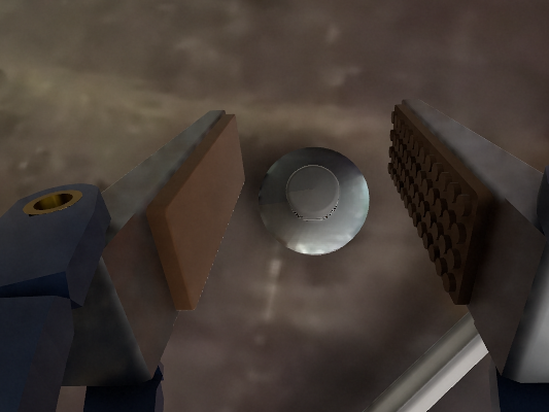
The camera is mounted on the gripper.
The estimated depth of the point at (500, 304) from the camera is 4.4 cm.
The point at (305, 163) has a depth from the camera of 11.5 cm.
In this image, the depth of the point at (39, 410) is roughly 2.2 cm.
